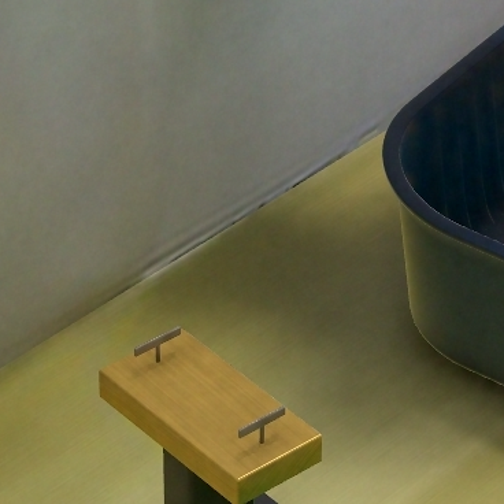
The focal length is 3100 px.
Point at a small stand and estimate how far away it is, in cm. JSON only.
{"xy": [203, 445], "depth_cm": 81.6}
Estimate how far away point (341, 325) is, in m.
0.960
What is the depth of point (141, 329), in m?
0.959
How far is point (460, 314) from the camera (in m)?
0.923
